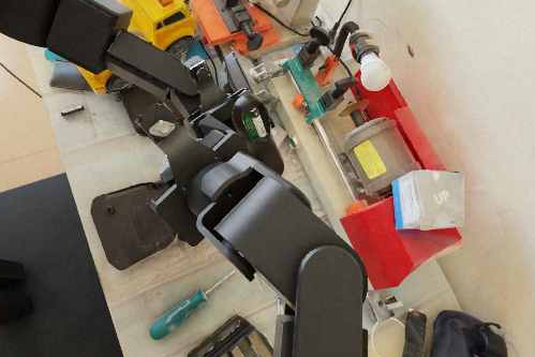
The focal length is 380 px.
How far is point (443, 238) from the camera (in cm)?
64.7
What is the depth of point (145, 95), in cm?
76.8
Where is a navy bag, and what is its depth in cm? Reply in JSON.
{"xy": [458, 355], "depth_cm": 69.4}
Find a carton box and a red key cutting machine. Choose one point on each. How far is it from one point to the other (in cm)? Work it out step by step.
Carton box: pixel (432, 197), depth ≈ 59.8 cm
Red key cutting machine: pixel (335, 140), depth ≈ 80.7 cm
Offset across the image ≈ 14.8 cm
Depth offset = 80.7 - 59.8 = 20.9 cm
Total distance = √(offset across the image² + depth offset²) = √(14.8² + 20.9²) = 25.6 cm
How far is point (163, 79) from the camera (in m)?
0.581
